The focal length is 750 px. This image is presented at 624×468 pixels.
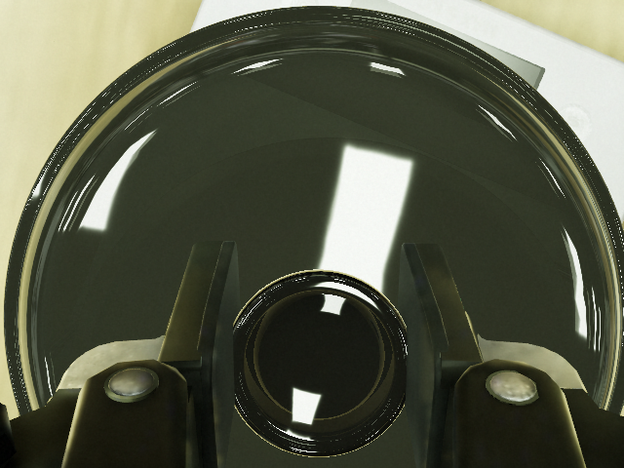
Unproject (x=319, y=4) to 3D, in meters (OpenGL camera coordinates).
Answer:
(0.002, 0.070, -0.229)

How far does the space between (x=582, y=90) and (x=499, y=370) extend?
17.1 cm

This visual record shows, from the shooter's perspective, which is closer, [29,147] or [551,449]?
[551,449]

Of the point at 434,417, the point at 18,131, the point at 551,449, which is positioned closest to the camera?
the point at 551,449

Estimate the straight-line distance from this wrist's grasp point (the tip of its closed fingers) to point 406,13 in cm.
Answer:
13.0

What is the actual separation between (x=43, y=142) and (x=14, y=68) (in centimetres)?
2.6

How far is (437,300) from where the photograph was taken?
0.104 meters

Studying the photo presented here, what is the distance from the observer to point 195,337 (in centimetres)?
9.5

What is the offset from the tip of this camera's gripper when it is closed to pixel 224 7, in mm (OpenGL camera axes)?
(-28, 79, -101)

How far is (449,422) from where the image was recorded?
8.9cm

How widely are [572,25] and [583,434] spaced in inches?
7.72

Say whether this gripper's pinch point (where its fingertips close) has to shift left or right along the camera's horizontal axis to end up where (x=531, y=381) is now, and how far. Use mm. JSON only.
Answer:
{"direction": "right", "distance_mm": 23}

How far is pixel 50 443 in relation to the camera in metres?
0.081

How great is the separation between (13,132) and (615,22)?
0.668 ft

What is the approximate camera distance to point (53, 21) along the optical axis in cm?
24.6

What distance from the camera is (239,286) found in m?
0.127

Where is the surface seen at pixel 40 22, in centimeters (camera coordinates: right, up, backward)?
(-9.0, 7.0, -24.6)

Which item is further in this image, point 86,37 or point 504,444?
point 86,37

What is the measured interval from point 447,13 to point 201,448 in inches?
6.84

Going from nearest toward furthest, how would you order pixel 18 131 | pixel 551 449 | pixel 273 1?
1. pixel 551 449
2. pixel 273 1
3. pixel 18 131

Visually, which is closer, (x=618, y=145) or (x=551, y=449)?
(x=551, y=449)

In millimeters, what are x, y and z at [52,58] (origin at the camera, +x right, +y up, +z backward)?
(-86, 58, -247)

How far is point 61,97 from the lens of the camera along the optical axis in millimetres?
249

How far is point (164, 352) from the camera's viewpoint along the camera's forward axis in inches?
3.61

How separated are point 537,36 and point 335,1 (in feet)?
0.207

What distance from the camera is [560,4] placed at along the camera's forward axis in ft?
0.809

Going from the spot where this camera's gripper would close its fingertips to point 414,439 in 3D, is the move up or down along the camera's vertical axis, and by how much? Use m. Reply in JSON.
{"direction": "down", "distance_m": 0.019}
